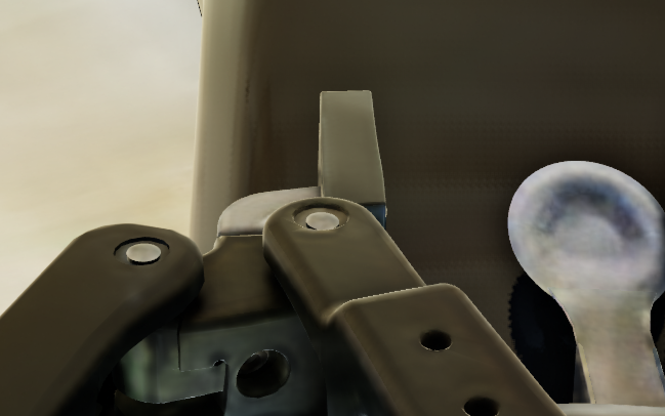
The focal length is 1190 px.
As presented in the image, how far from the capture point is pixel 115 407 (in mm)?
126

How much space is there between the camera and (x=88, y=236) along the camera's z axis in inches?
4.73

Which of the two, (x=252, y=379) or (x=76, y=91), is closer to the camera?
(x=252, y=379)

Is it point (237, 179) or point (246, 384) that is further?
point (237, 179)

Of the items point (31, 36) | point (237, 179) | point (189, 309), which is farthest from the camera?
point (31, 36)

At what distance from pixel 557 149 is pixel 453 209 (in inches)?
0.81

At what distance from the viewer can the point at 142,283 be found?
0.369ft

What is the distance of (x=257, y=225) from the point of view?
0.135m

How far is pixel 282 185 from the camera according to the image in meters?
0.202

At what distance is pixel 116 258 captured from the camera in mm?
117

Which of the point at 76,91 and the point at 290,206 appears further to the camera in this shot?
the point at 76,91

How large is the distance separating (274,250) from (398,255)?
0.042 ft

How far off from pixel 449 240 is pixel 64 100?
0.149 metres

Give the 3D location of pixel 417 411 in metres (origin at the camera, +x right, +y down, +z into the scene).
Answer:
(0.006, 0.015, 0.088)

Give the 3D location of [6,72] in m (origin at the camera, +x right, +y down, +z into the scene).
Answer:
(-0.083, -0.034, 0.297)

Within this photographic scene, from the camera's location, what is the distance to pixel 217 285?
12.2cm

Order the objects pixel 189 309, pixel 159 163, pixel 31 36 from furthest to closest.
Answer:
pixel 159 163 > pixel 31 36 > pixel 189 309

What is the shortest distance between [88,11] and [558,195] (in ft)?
0.475

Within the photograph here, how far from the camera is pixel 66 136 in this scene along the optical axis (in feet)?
1.044

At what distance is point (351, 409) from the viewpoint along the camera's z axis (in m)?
0.101

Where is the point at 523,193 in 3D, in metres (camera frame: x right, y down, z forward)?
(0.028, -0.002, 0.175)

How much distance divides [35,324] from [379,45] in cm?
12.2
